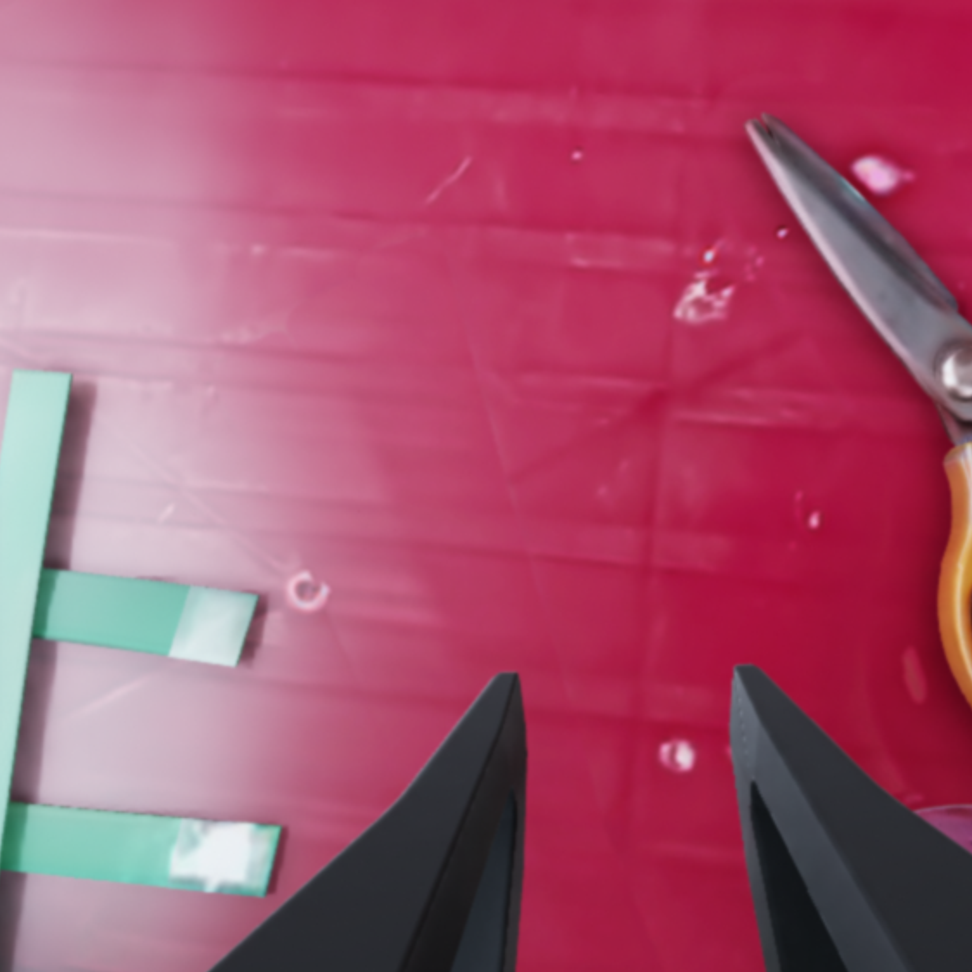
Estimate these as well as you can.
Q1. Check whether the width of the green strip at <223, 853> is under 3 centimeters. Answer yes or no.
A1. yes

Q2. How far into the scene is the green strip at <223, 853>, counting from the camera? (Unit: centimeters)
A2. 19.9 centimeters from the camera.

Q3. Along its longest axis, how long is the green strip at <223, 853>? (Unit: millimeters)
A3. About 71 millimeters.

